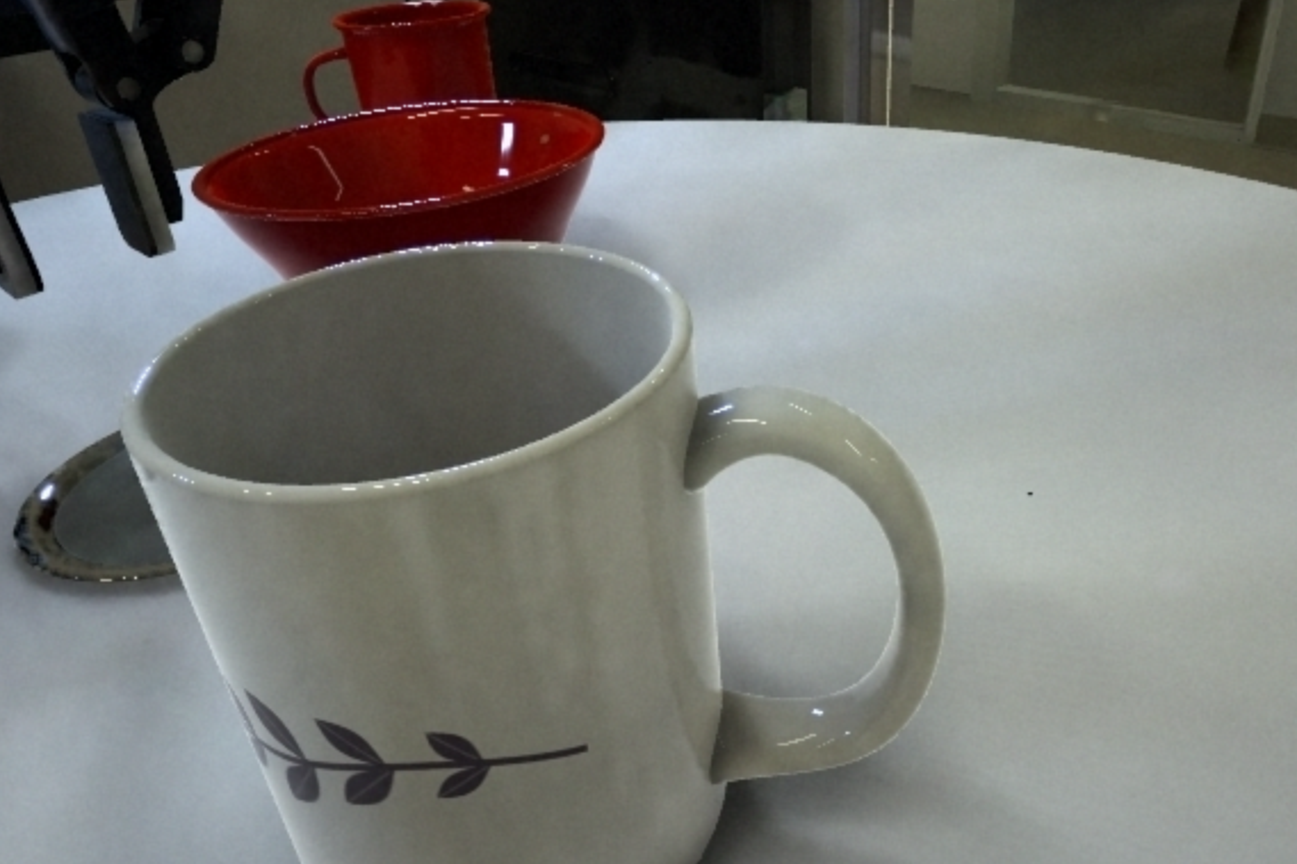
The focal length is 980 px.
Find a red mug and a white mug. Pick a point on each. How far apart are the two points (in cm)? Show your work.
Red mug: at (395, 44), depth ≈ 54.7 cm
White mug: at (482, 432), depth ≈ 19.8 cm
Difference across the image ≈ 24.2 cm
Depth difference = 54.7 − 19.8 = 34.9 cm
Total distance = √(difference across the image² + depth difference²) = √(24.2² + 34.9²) = 42.5 cm
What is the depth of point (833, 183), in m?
0.513
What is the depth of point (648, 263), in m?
0.430
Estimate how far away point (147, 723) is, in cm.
21.4
